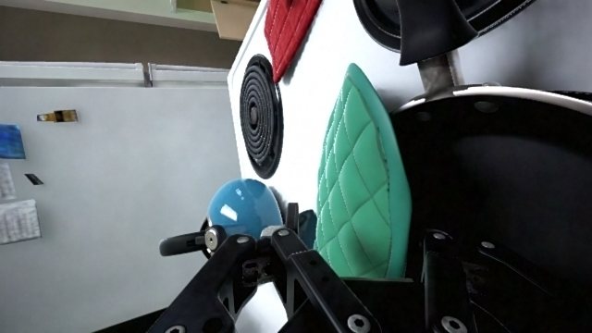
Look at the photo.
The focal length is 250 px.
- The red cloth at <288, 26> and the refrigerator at <197, 73>: which one is nearer to the camera?
[A] the refrigerator
[B] the red cloth
- B
- Quick check: how far is the refrigerator at <197, 73> from the red cloth at <288, 26>?
[A] 50.8 inches
[B] 12.3 inches
[C] 25.0 inches
- C
- What's the distance from my viewpoint to the coil stove burner at <265, 117>?
[A] 29.5 inches
[B] 18.3 inches
- B
